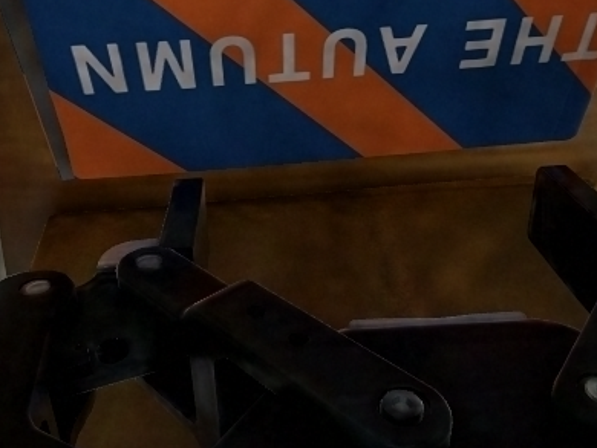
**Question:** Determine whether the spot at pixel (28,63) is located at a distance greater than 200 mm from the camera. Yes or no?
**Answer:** no

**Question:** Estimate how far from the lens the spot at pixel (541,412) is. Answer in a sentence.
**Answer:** It's roughly 84 mm from the lens.

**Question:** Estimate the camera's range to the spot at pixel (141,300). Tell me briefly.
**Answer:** Maybe 108 mm.

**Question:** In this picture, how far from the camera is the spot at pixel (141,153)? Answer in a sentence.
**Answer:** The depth is 173 mm.

